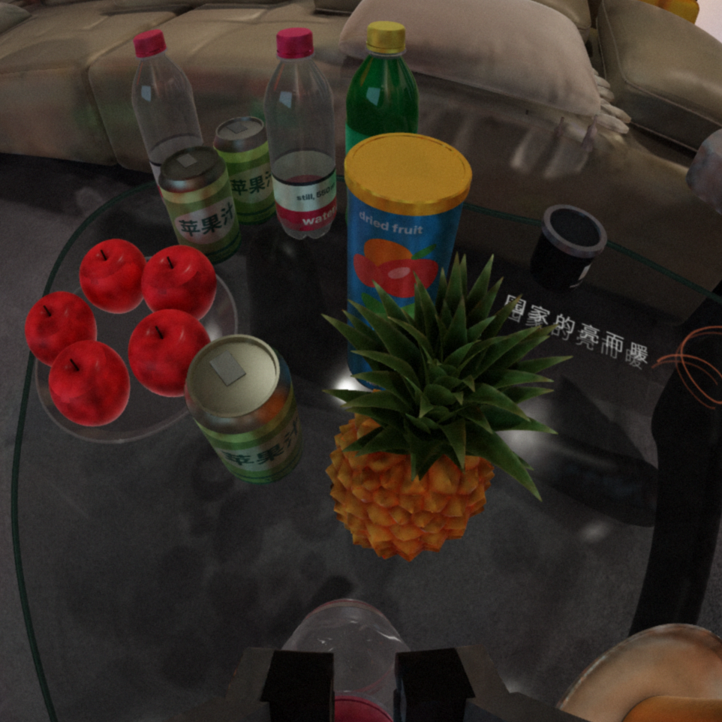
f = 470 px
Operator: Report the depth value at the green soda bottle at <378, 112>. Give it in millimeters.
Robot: Close to 338 millimeters.
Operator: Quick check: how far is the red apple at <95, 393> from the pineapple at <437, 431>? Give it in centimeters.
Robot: Roughly 25.8 centimeters in a straight line.
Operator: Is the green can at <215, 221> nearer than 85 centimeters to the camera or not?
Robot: yes
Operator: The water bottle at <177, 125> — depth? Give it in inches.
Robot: Roughly 15.9 inches.
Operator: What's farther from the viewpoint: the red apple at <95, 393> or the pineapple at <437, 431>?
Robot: The red apple, it's more distant.
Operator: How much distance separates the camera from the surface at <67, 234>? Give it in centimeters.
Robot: About 104.2 centimeters from the camera.
